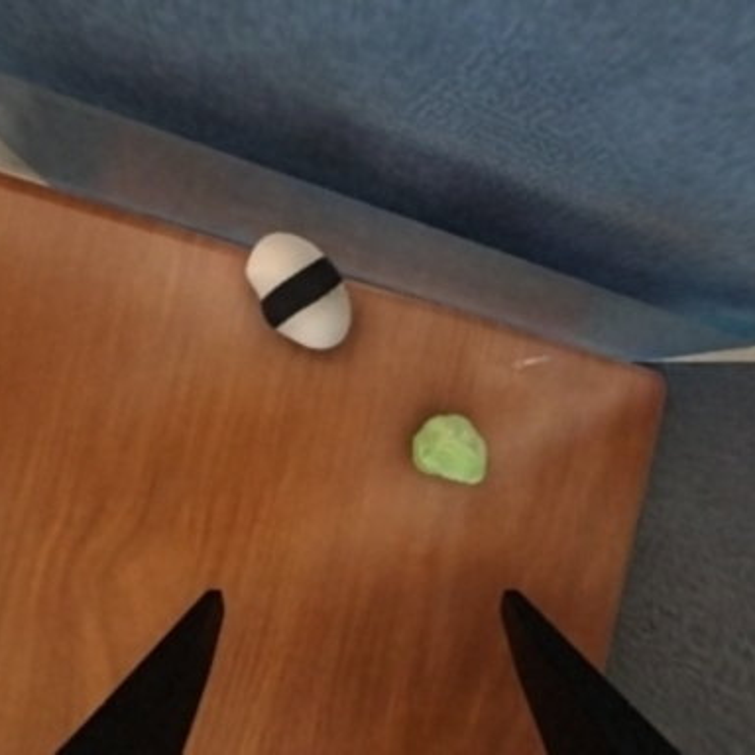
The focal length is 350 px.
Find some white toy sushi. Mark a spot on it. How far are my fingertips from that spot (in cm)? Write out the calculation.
Where the fingertips would meet: pixel (362, 600), depth ≈ 11.0 cm
White toy sushi: pixel (286, 303), depth ≈ 14.2 cm
Forward = object depth - fingertip depth = 14.2 - 11.0 = 3.2 cm
Right of the fingertips ≈ -3.0 cm
Down from the fingertips ≈ -10.0 cm
Straight-line distance = sqrt(forward^2 + right^2 + down^2) = sqrt(3.2^2 + (-3.0)^2 + (-10.0)^2) = 10.9 cm
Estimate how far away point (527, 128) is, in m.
0.153
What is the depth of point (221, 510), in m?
0.174
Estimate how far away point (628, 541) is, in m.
0.227
